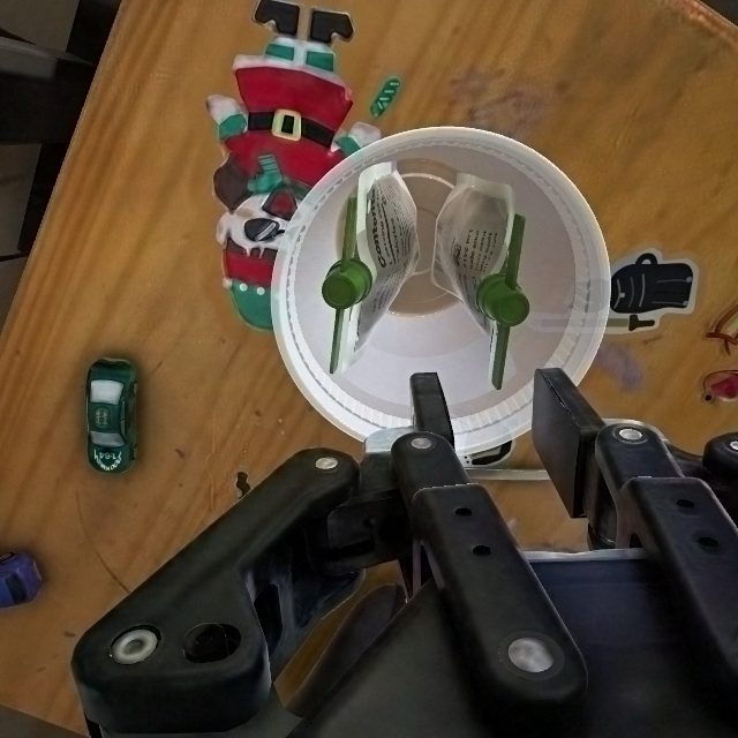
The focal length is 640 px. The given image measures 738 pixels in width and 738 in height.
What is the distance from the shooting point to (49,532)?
1.369ft

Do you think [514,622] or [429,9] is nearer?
[514,622]

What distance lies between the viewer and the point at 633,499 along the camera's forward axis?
98mm

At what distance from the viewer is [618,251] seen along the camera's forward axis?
1.156 ft

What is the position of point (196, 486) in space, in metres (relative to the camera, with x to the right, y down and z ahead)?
(-0.109, 0.074, 0.405)

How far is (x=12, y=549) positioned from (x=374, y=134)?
351 mm

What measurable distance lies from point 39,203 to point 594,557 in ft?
4.184

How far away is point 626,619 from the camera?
3.24 inches

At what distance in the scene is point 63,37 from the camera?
115.0cm

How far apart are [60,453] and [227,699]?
367mm

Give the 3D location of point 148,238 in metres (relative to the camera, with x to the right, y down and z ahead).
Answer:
(-0.121, -0.072, 0.349)

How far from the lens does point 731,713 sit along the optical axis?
6.7 cm

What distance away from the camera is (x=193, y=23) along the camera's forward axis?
12.30 inches

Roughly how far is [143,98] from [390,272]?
0.167m

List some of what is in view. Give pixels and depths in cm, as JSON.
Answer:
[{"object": "drink pouch", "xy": [390, 239], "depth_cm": 26.9}, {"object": "dark green toy car", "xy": [108, 451], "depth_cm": 38.0}]

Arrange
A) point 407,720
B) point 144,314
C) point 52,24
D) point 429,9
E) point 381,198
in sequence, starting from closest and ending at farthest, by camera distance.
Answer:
point 407,720
point 381,198
point 429,9
point 144,314
point 52,24

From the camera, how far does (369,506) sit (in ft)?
0.384
